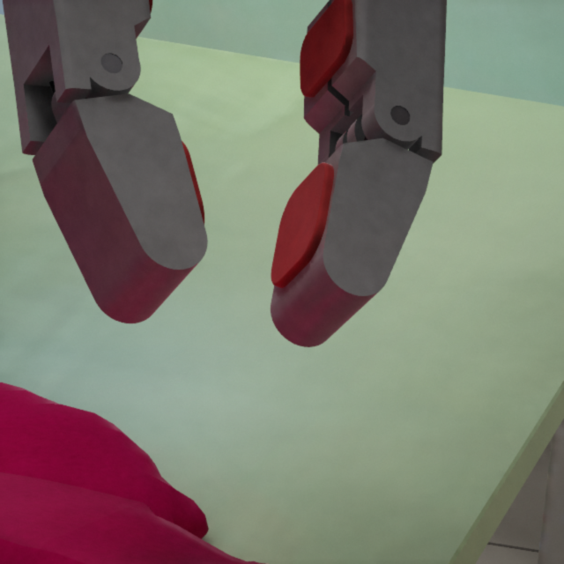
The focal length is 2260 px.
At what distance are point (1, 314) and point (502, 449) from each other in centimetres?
21.0

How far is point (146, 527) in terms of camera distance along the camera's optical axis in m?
0.654

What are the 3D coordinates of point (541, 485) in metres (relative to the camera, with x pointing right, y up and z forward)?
(0.279, -0.219, 2.435)

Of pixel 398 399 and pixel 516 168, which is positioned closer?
pixel 398 399

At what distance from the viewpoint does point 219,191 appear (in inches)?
40.29

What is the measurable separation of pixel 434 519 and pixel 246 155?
36.9 cm

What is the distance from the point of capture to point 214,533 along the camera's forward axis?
28.30 inches

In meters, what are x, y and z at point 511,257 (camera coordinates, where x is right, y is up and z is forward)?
(0.098, 0.010, 0.967)

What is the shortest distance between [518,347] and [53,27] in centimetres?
34.0

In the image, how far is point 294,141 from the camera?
1.098 metres

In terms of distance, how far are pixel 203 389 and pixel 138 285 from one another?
0.249m

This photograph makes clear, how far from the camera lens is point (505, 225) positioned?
1005mm

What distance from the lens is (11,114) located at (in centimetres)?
111.1

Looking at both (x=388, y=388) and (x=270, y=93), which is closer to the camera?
(x=388, y=388)

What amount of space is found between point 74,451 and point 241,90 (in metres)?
0.487

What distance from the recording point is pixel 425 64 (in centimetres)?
62.6

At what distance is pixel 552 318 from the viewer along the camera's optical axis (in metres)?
0.906

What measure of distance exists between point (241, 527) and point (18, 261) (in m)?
0.241

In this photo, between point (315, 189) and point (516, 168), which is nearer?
point (315, 189)

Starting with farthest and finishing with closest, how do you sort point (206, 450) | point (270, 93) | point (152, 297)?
point (270, 93) > point (206, 450) > point (152, 297)

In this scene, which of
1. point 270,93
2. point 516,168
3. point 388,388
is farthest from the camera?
point 270,93

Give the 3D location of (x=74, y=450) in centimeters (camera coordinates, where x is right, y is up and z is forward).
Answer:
(-6.5, -5.3, 71.2)

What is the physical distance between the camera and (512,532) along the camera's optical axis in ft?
7.639
